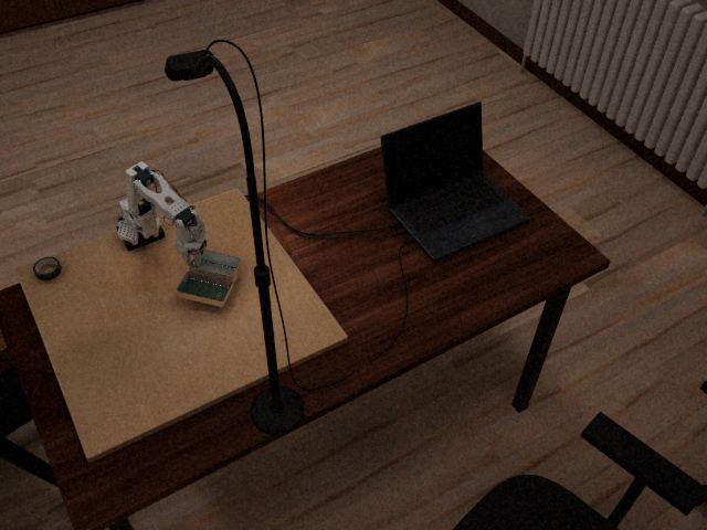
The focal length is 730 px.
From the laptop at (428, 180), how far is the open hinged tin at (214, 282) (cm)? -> 66 centimetres.
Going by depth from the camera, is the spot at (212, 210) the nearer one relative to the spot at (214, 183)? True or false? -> True.
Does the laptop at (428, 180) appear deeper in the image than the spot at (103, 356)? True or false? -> True.
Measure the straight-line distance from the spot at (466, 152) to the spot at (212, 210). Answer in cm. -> 72 centimetres.
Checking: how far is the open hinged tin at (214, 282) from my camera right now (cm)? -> 176 centimetres.
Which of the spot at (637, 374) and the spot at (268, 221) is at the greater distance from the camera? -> The spot at (637, 374).
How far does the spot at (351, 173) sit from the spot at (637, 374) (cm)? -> 127 centimetres.
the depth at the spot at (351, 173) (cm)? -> 211 centimetres.
